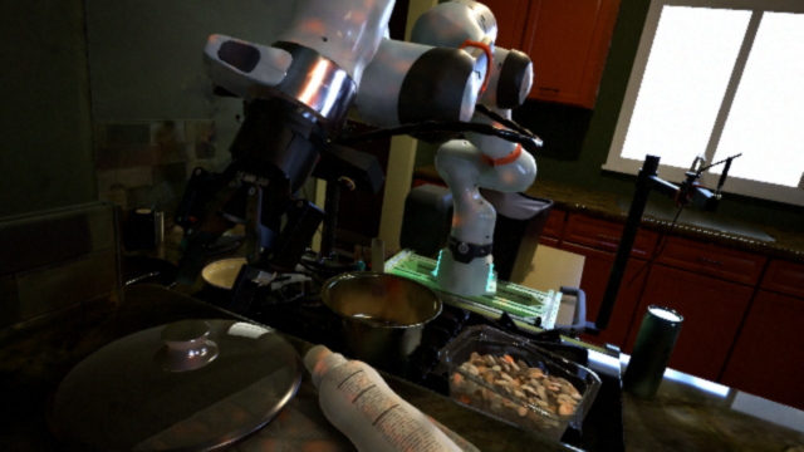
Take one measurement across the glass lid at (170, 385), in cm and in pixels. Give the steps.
Real size ≈ 18.8 cm
Edge pixels: (55, 385), (298, 385)
Size in the image = 298 - 55 = 243 px
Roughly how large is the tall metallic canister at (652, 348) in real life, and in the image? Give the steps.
Real size ≈ 15.8 cm
Edge pixels: (635, 395), (667, 309)
Size in the image = √((667 - 635)² + (395 - 309)²) = 92 px
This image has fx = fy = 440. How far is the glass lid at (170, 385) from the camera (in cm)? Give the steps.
Distance from the camera = focal length × real size / size in the image = 440 × 18.8 / 243 = 34.0 cm
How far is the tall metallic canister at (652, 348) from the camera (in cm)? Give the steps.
Distance from the camera = focal length × real size / size in the image = 440 × 15.8 / 92 = 75.6 cm
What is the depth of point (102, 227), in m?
0.461
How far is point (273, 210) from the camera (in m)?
0.376
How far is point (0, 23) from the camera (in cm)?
35.3
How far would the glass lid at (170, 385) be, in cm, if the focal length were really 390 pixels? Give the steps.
Distance from the camera = focal length × real size / size in the image = 390 × 18.8 / 243 = 30.2 cm
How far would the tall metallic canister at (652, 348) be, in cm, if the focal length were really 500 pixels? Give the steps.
Distance from the camera = focal length × real size / size in the image = 500 × 15.8 / 92 = 85.9 cm
